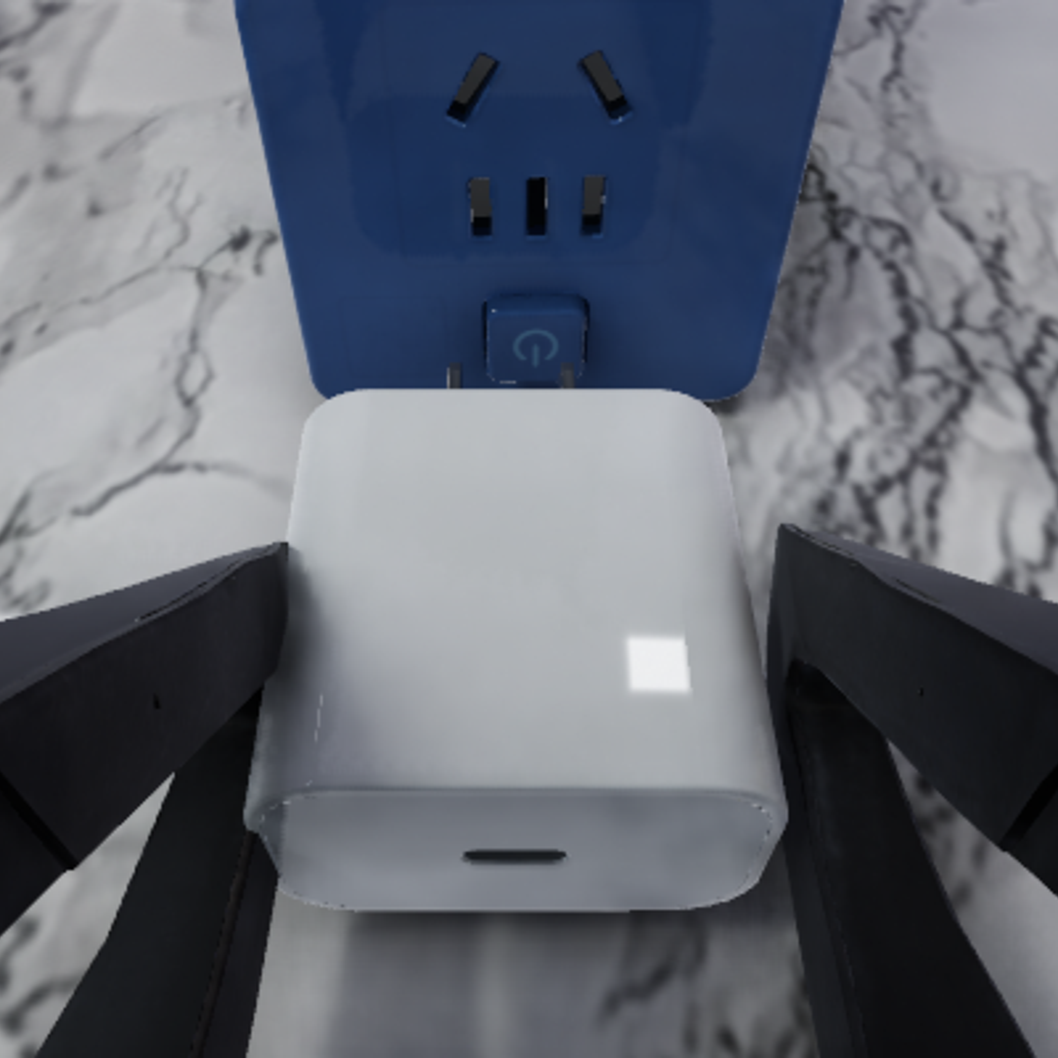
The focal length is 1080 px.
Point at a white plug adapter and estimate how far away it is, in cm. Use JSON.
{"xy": [458, 728], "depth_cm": 8.2}
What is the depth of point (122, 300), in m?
0.164
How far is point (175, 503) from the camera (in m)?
0.140
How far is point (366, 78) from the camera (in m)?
0.109
